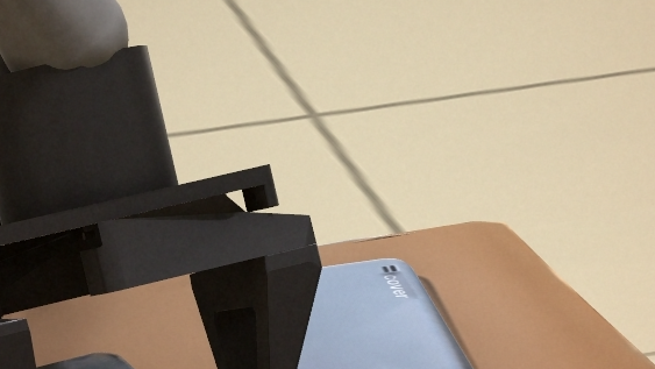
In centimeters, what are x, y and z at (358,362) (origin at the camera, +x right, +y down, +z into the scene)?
(1.1, 6.1, 119.2)

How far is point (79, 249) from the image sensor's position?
1.105m

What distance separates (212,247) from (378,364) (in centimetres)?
13.4

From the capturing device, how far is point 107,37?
3.503 feet

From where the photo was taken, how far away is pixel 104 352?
1.207 m

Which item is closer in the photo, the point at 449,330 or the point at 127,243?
the point at 127,243

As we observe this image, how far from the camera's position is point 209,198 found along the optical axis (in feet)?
3.518

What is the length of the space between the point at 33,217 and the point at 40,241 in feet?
0.161

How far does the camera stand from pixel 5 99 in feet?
3.509

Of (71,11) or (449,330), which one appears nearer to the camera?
(71,11)

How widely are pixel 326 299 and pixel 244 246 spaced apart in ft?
0.556

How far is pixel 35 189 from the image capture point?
106.8 cm

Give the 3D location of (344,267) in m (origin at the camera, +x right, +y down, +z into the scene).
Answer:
(0.006, 0.030, 1.269)

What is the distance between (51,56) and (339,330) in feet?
0.655

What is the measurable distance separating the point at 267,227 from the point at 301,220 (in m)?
0.011

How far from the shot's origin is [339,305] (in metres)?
1.237

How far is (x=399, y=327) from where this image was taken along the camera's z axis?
3.993 ft

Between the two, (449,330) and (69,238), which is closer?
(69,238)

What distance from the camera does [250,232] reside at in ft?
3.541

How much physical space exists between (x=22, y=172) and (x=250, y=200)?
2.91 inches

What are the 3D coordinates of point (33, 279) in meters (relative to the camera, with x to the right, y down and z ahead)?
(-0.093, 0.030, 1.098)
